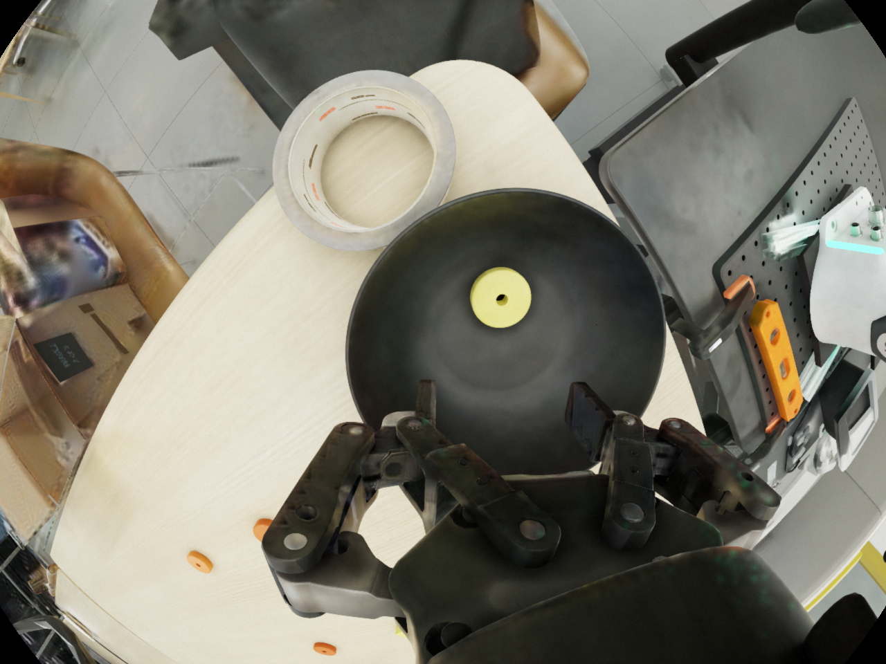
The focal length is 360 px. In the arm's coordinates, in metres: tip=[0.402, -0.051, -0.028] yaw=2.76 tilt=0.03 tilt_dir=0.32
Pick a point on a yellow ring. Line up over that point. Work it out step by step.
Yellow ring: at (514, 302)
Where the gripper would land: (483, 344)
Gap right in the image ~ 0.015 m
Gap up in the image ~ 0.032 m
Image right, in the arm's axes = (cos(yaw), sin(yaw)) = (cos(2.76), sin(2.76)) = (-0.928, 0.372)
Image up, in the arm's axes = (-sin(yaw), cos(yaw)) = (-0.372, -0.928)
Move = gap right * image right + gap up * image up = 0.015 * (-0.928, 0.372) + 0.032 * (-0.372, -0.928) = (-0.026, -0.024) m
New position = tip + move = (0.402, -0.051) + (-0.026, -0.024) = (0.376, -0.075) m
Distance to move = sqrt((-0.026)**2 + (-0.024)**2) = 0.035 m
Lined up to begin with (within 0.02 m)? 0.035 >= 0.02, so no
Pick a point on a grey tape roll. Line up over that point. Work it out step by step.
Grey tape roll: at (309, 209)
Where the gripper would land: (483, 344)
Gap right in the image ~ -0.099 m
Gap up in the image ~ 0.084 m
Image right, in the arm's axes = (cos(yaw), sin(yaw)) = (cos(2.76), sin(2.76)) = (-0.928, 0.372)
Image up, in the arm's axes = (-sin(yaw), cos(yaw)) = (-0.372, -0.928)
Move = gap right * image right + gap up * image up = -0.099 * (-0.928, 0.372) + 0.084 * (-0.372, -0.928) = (0.061, -0.115) m
New position = tip + move = (0.402, -0.051) + (0.061, -0.115) = (0.463, -0.166) m
Distance to move = sqrt(0.061**2 + (-0.115)**2) = 0.130 m
Lined up to begin with (within 0.02 m)? 0.130 >= 0.02, so no
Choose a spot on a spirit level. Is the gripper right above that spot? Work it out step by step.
Spirit level: at (789, 384)
Where the gripper would land: (483, 344)
Gap right in the image ~ 0.395 m
Gap up in the image ~ -0.052 m
Image right, in the arm's axes = (cos(yaw), sin(yaw)) = (cos(2.76), sin(2.76)) = (-0.928, 0.372)
Image up, in the arm's axes = (-sin(yaw), cos(yaw)) = (-0.372, -0.928)
Move = gap right * image right + gap up * image up = 0.395 * (-0.928, 0.372) + (-0.052) * (-0.372, -0.928) = (-0.347, 0.195) m
New position = tip + move = (0.402, -0.051) + (-0.347, 0.195) = (0.055, 0.144) m
Distance to move = sqrt((-0.347)**2 + 0.195**2) = 0.398 m
Lined up (within 0.02 m)? 0.398 >= 0.02, so no
